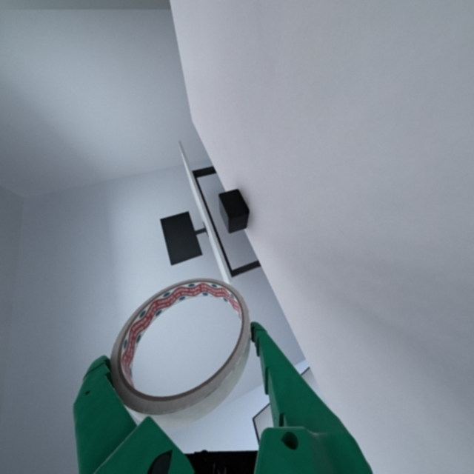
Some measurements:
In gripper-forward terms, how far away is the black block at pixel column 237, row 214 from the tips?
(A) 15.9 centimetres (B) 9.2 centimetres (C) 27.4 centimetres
(B) 9.2 centimetres

